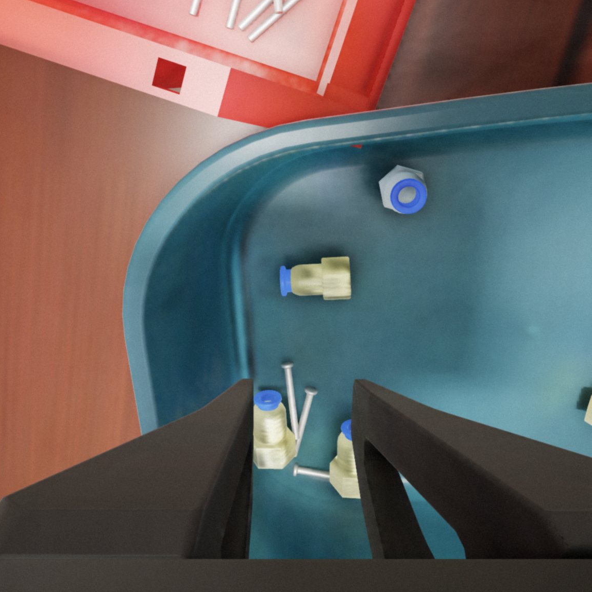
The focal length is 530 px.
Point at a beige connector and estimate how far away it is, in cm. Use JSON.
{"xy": [318, 275], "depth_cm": 17.9}
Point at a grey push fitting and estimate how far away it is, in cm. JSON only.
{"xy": [407, 182], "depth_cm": 15.5}
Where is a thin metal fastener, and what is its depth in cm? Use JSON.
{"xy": [195, 2], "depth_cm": 16.6}
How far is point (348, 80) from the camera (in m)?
0.149
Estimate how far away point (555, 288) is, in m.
0.183
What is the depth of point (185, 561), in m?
0.040
